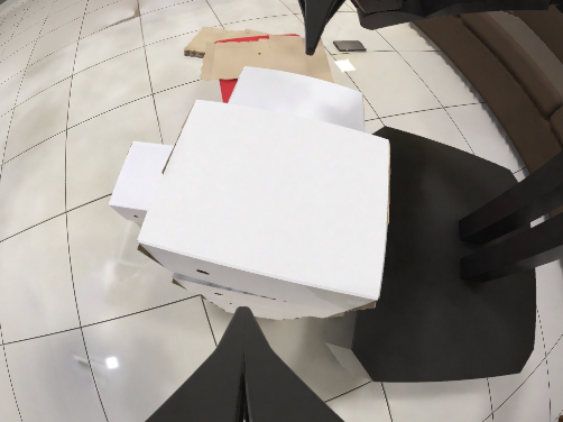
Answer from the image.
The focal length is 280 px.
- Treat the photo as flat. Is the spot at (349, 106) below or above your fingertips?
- Above.
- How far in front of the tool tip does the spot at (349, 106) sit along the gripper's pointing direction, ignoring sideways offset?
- 0.216 m.
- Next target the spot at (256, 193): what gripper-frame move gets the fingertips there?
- 0.008 m right, 0.026 m up, 0.071 m forward.
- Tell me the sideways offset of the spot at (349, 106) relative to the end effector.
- 0.114 m right.
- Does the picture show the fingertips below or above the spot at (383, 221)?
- Below.
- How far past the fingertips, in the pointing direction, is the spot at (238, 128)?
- 0.105 m.
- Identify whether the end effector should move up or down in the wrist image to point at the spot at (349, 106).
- Up.
